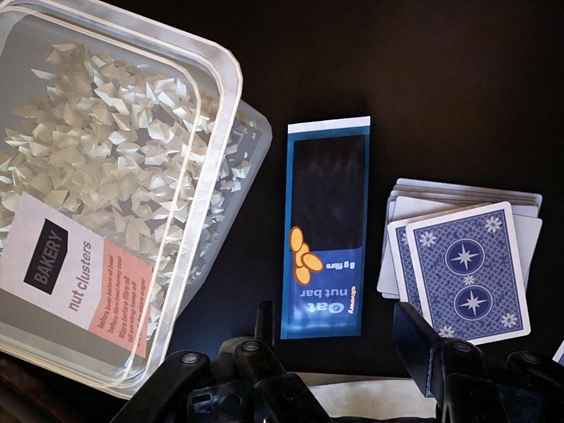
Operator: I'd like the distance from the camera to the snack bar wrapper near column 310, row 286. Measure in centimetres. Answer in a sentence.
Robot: Measured from the camera, the snack bar wrapper near column 310, row 286 is 21.9cm away.
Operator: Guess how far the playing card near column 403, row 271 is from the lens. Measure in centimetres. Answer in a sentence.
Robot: Looking through the camera, the playing card near column 403, row 271 is about 22.2cm away.
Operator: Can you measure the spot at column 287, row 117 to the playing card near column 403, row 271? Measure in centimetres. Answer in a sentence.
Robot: distance from the spot at column 287, row 117 to the playing card near column 403, row 271 is roughly 12.1cm
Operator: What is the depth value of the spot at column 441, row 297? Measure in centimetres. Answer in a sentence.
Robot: In camera coordinates, the spot at column 441, row 297 has a depth of 22.2cm.
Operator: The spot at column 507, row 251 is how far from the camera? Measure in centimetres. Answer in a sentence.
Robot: From where the picture was taken, the spot at column 507, row 251 is about 21.5cm away.
